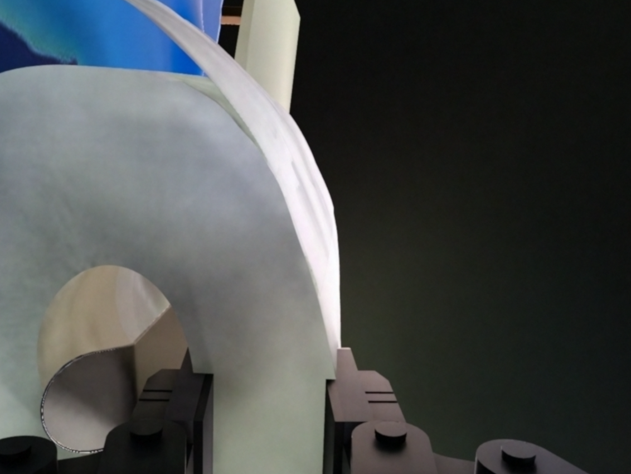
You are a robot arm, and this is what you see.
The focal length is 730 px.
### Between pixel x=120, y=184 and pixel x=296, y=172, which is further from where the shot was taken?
pixel x=296, y=172

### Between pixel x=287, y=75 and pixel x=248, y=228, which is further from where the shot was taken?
pixel x=287, y=75

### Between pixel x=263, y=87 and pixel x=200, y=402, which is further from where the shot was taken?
pixel x=263, y=87

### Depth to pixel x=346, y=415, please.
about 4.8 inches

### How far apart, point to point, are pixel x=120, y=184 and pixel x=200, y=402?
about 1.6 inches

